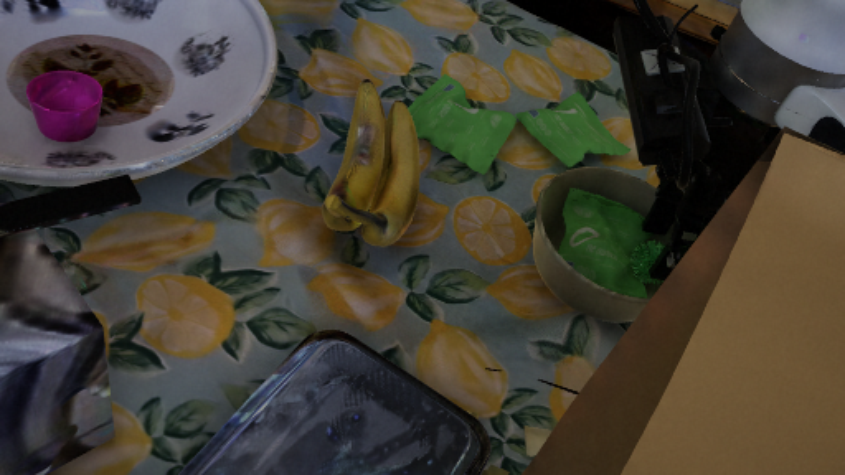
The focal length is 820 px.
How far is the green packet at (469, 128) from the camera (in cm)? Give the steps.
Physical size ≈ 9.6 cm
Edge pixels: (417, 97), (499, 146)
Apparent size = √((499 − 417)² + (146 − 97)²) = 96 px
Depth = focal length × physical size ÷ apparent size = 820 × 9.6 ÷ 96 = 82.0 cm
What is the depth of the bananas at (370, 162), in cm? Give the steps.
Physical size ≈ 6.7 cm
Edge pixels: (345, 154), (418, 177)
Apparent size = √((418 − 345)² + (177 − 154)²) = 77 px
Depth = focal length × physical size ÷ apparent size = 820 × 6.7 ÷ 77 = 71.4 cm
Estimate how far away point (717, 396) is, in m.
0.27
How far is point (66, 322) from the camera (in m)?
0.43
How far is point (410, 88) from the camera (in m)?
0.84
